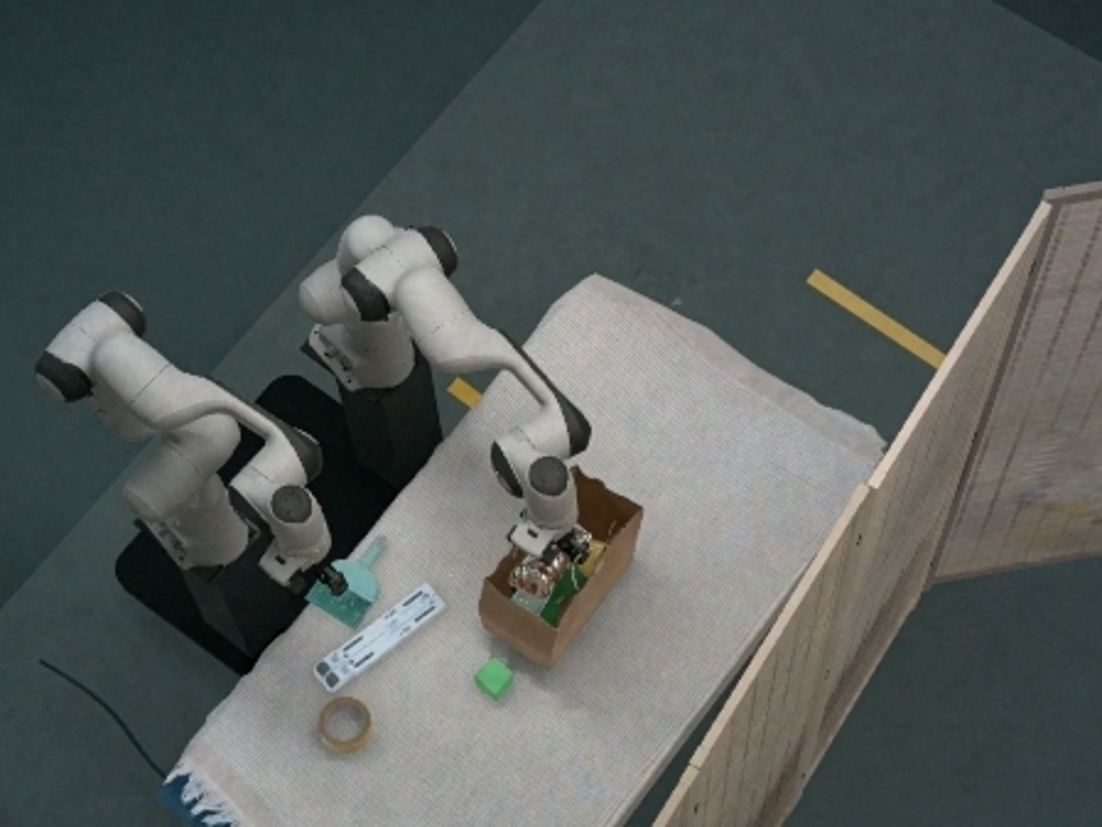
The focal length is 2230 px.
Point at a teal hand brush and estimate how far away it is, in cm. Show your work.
Pixel: (366, 592)
Edges: (331, 613), (383, 535)
Apparent size = √((383 − 331)² + (613 − 535)²) = 94 px
Real size ≈ 19.1 cm
Distance = focal length × real size ÷ apparent size = 2230 × 19.1 ÷ 94 = 453.1 cm
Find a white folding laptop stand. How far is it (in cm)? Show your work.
Pixel: (403, 622)
Edges: (320, 681), (436, 596)
Apparent size = √((436 − 320)² + (681 − 596)²) = 144 px
Real size ≈ 28.0 cm
Distance = focal length × real size ÷ apparent size = 2230 × 28.0 ÷ 144 = 433.6 cm
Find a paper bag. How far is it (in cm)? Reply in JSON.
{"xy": [533, 639], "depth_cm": 413.7}
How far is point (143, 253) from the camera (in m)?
5.519
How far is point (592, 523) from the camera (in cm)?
431.9
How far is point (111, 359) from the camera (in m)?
3.759
